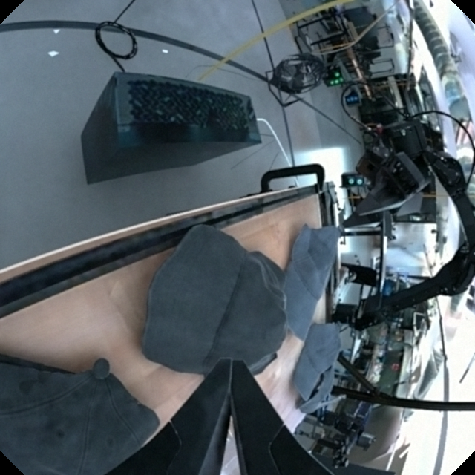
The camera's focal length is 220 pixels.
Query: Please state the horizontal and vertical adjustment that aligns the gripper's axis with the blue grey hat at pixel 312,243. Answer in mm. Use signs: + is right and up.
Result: (135, -19)
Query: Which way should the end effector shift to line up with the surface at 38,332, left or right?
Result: left
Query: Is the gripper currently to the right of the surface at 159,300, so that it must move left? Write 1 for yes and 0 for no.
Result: 1
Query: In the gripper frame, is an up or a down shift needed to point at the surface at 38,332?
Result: down
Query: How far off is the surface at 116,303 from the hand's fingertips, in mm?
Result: 132
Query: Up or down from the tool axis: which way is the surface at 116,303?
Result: down
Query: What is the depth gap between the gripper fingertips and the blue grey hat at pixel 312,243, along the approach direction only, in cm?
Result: 30.8
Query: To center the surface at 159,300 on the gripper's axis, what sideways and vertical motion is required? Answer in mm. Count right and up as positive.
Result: (-54, -10)
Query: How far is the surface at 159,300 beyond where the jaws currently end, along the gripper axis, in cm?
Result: 7.5
